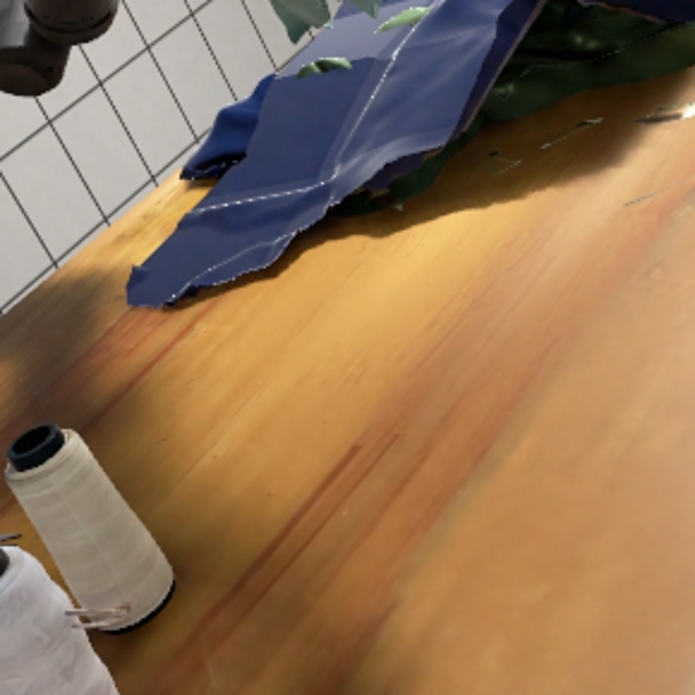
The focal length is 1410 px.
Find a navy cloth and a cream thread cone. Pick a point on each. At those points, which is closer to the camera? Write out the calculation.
Navy cloth: at (336, 144), depth ~ 130.3 cm
Cream thread cone: at (113, 552), depth ~ 81.4 cm
Comparison: 81.4 < 130.3
Answer: cream thread cone
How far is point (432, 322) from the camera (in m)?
1.01
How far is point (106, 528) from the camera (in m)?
0.81
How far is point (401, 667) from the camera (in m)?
0.71
